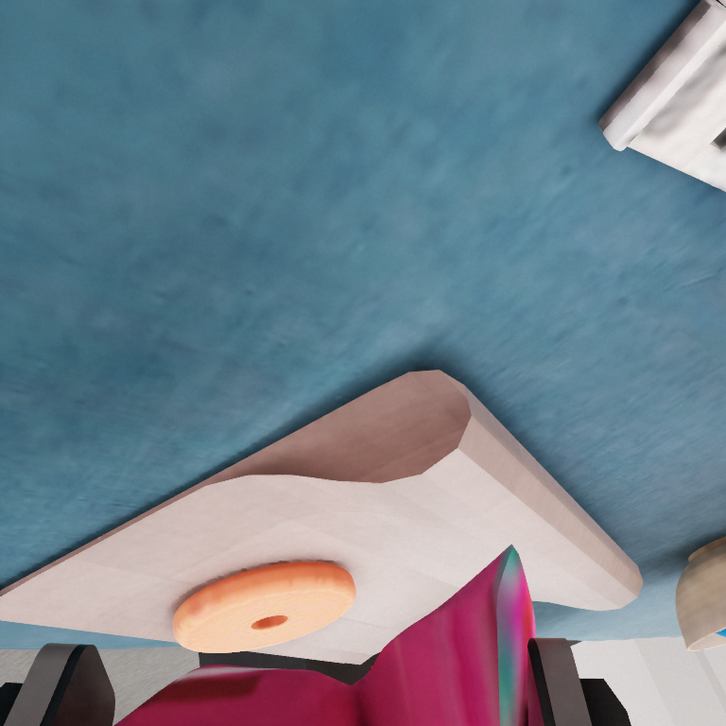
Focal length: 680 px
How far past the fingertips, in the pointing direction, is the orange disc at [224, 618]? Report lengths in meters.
0.115 m
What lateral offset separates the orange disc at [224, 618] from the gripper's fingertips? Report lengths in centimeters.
left: 5.2 cm
